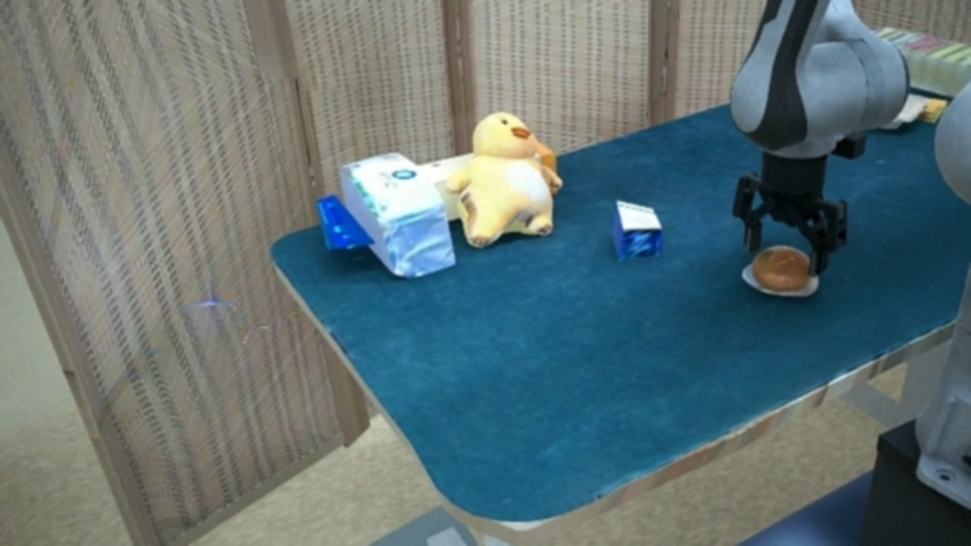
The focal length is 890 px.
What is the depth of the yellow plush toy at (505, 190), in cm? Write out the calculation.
True span ≈ 17.7 cm
Edge pixels: (477, 126), (524, 233)
Apparent span = √((524 − 477)² + (233 − 126)²) = 117 px
Depth = focal length × true span ÷ apparent span = 890 × 17.7 ÷ 117 = 134.6 cm
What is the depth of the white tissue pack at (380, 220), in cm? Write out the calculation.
True span ≈ 18.0 cm
Edge pixels: (323, 235), (444, 204)
Apparent span = √((444 − 323)² + (235 − 204)²) = 125 px
Depth = focal length × true span ÷ apparent span = 890 × 18.0 ÷ 125 = 128.2 cm
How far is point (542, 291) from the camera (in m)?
1.173
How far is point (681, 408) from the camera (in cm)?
94.9
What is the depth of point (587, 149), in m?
1.569
